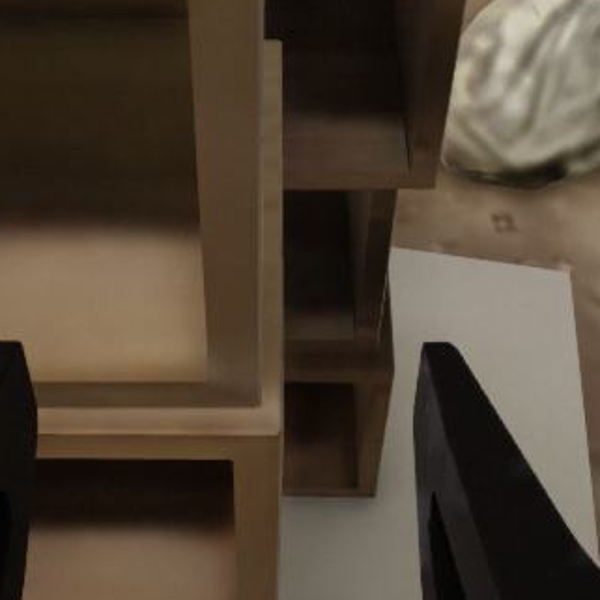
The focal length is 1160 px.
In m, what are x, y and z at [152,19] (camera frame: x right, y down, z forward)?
(-0.028, -0.053, 0.213)

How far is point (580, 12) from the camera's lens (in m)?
0.610

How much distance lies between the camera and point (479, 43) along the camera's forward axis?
0.611 metres

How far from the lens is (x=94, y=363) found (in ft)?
0.546

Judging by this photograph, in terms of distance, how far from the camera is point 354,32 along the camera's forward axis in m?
0.344

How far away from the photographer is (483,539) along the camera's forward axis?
0.093 m

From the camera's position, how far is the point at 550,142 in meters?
0.570

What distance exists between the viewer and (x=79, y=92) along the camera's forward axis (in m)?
0.200

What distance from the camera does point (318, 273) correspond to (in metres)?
0.399

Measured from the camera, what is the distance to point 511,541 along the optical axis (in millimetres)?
92

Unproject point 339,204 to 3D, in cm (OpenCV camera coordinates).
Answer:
(1.4, -3.5, 41.8)

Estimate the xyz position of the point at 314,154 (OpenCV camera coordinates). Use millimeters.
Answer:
(4, -40, 313)

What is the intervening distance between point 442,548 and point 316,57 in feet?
0.789
